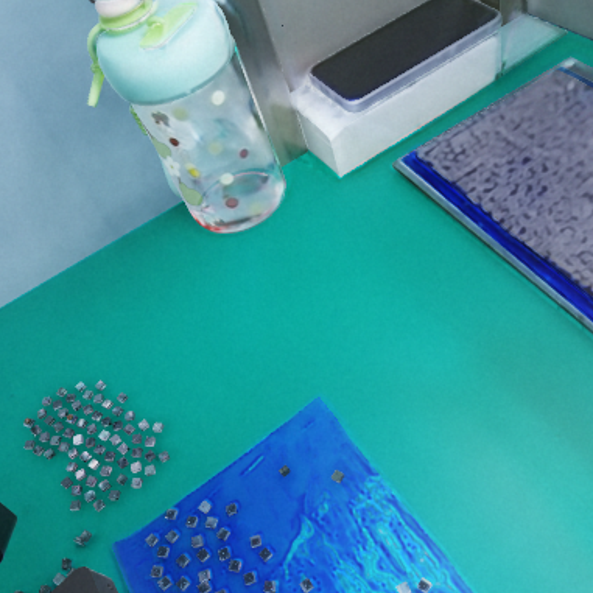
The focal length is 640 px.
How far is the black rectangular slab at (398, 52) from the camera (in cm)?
55.6
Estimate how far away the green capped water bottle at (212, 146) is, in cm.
49.0
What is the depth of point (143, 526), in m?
0.39
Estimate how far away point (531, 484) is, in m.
0.35
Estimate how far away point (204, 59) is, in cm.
41.3
